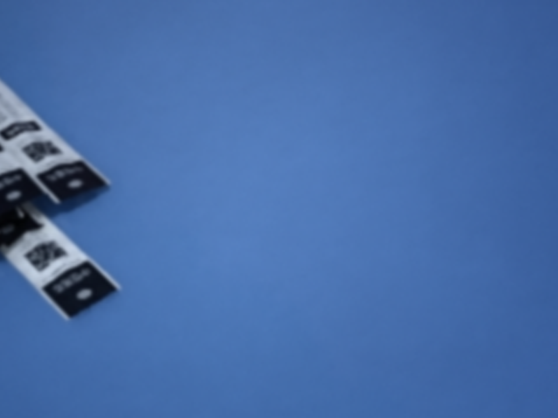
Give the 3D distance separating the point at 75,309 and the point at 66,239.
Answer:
About 44 millimeters.
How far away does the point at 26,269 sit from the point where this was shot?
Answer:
About 836 millimeters.
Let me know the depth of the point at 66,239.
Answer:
About 846 millimeters.
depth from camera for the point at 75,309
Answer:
About 813 millimeters.
